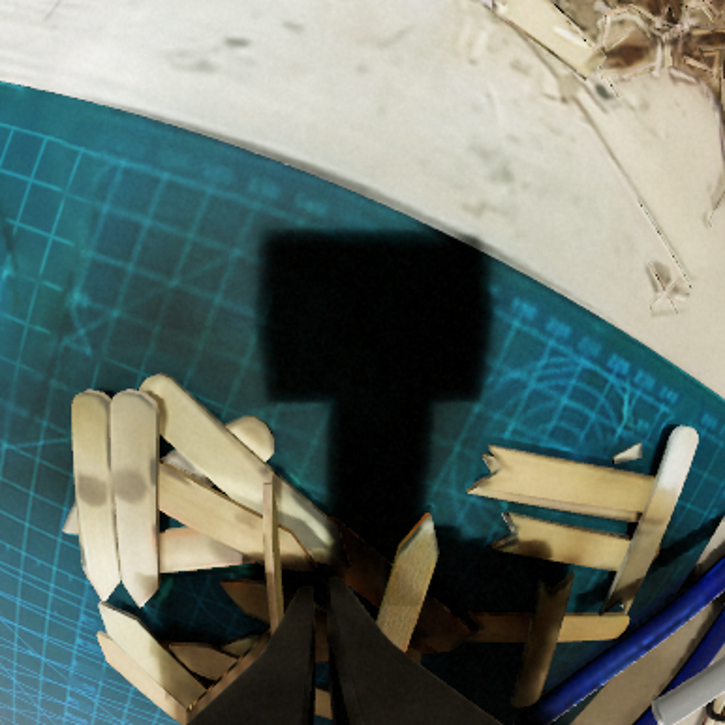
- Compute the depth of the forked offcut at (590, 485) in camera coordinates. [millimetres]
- About 115 mm from the camera.
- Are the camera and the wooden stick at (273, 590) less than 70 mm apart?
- no
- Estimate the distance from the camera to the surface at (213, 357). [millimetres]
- Approximately 104 mm.
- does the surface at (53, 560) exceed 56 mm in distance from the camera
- yes
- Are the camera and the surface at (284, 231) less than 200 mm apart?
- yes
